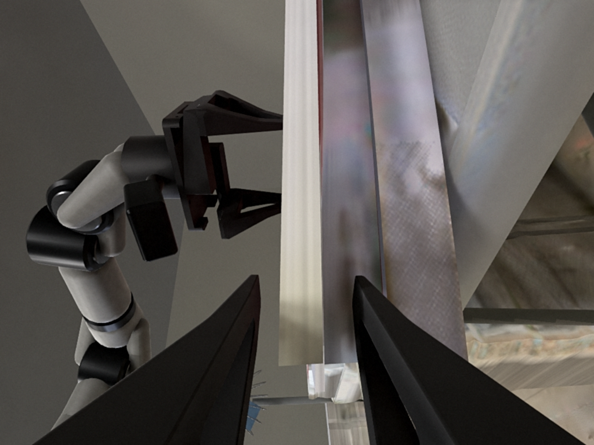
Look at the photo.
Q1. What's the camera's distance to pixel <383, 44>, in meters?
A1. approx. 0.174 m

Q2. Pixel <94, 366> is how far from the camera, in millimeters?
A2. approx. 475 mm

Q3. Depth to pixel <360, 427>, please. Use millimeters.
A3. approx. 1674 mm

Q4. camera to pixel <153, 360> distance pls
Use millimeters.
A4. approx. 62 mm

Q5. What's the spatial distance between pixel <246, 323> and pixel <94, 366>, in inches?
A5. approx. 20.2 in

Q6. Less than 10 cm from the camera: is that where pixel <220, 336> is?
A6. yes

